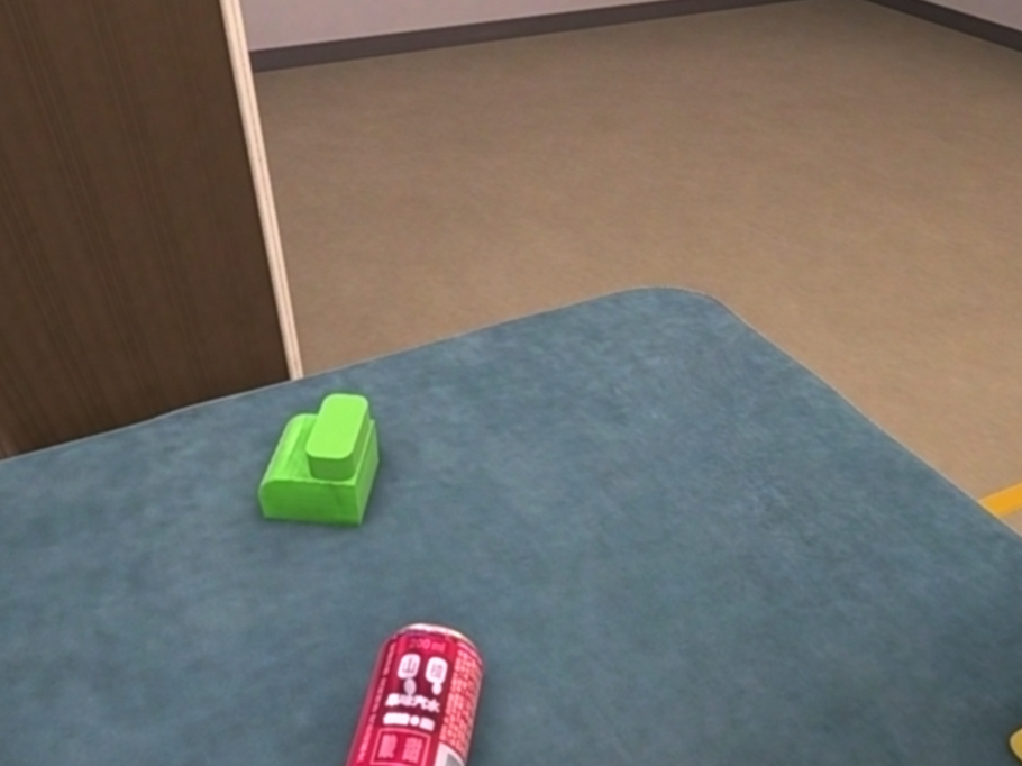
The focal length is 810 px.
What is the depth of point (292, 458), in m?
0.501
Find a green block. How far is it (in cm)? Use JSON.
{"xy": [329, 463], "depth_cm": 47.8}
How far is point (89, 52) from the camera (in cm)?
98.9
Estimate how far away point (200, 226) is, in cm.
120.1
